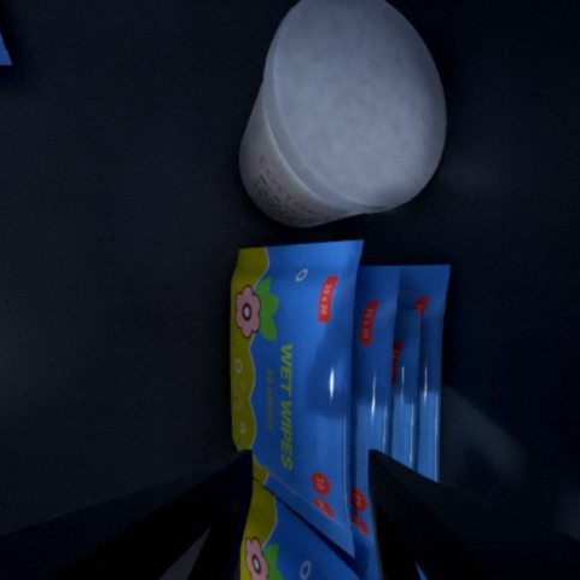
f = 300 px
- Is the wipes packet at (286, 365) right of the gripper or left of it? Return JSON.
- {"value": "left"}
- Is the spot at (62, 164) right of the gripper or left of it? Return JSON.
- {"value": "left"}
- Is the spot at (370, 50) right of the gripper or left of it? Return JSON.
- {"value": "right"}
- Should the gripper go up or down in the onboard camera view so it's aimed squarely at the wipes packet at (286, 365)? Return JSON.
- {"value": "up"}
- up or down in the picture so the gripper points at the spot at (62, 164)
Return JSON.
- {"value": "up"}
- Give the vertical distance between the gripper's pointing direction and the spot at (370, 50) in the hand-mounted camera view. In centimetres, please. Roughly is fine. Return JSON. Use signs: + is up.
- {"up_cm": 14}
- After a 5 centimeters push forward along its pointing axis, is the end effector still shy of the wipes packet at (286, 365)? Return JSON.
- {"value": false}
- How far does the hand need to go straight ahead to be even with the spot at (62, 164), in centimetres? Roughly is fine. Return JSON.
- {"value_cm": 5}
